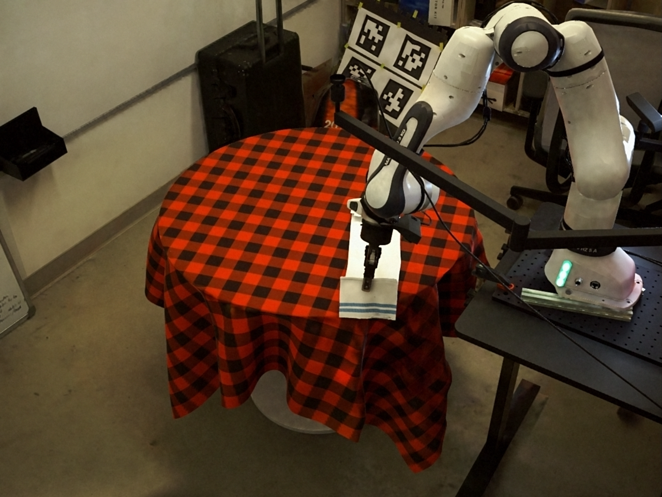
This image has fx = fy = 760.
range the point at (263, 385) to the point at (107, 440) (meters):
0.54
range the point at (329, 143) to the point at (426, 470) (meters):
1.09
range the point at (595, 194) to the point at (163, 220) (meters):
1.20
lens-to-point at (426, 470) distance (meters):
2.40
